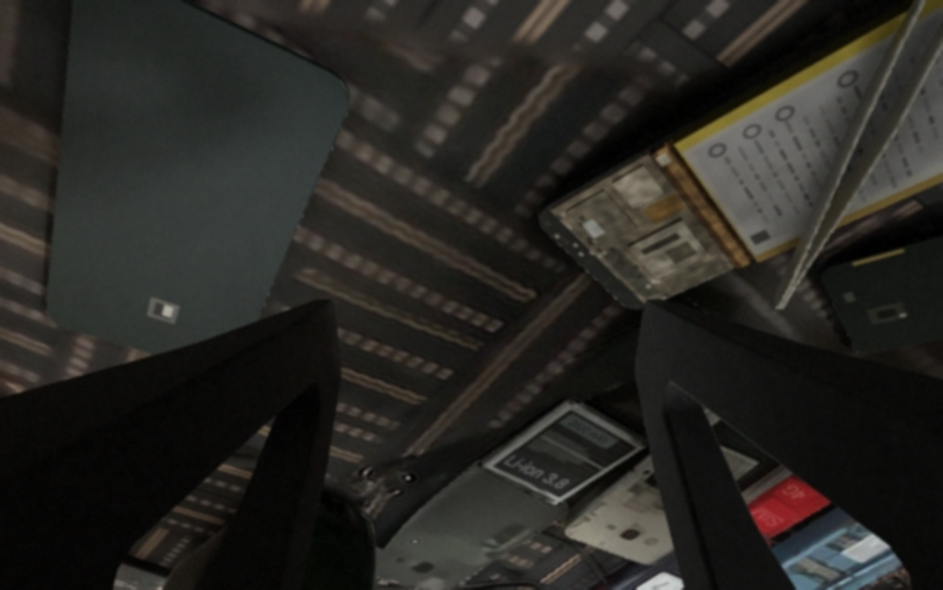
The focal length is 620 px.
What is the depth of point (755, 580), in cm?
7.5
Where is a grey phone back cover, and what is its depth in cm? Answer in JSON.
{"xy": [448, 533], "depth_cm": 34.3}
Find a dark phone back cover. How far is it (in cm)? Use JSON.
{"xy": [878, 314], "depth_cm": 24.8}
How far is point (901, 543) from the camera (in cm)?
4.3
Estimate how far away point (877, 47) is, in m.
0.154
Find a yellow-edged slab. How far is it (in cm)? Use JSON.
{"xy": [762, 207], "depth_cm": 19.5}
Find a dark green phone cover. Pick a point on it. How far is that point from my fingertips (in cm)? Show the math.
Where the fingertips would meet: pixel (488, 333), depth ≈ 10.2 cm
Dark green phone cover: pixel (131, 264), depth ≈ 21.5 cm
Ahead = object depth - fingertip depth = 21.5 - 10.2 = 11.3 cm
Right of the fingertips ≈ -12.1 cm
Down from the fingertips ≈ -1.7 cm
Distance = √(ahead² + right² + down²) = √(11.3² + (-12.1)² + (-1.7)²) = 16.6 cm
